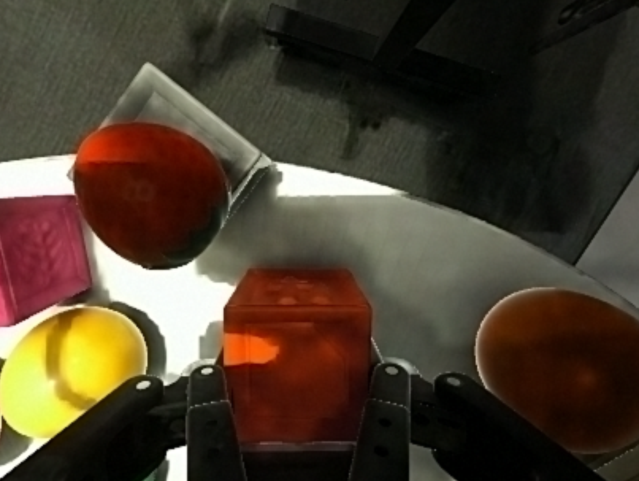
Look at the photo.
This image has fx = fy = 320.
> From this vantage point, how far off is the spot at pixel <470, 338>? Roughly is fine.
approx. 20 cm
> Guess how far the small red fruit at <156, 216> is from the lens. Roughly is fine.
approx. 8 cm
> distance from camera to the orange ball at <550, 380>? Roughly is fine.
approx. 14 cm
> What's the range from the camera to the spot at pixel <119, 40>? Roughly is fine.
approx. 79 cm
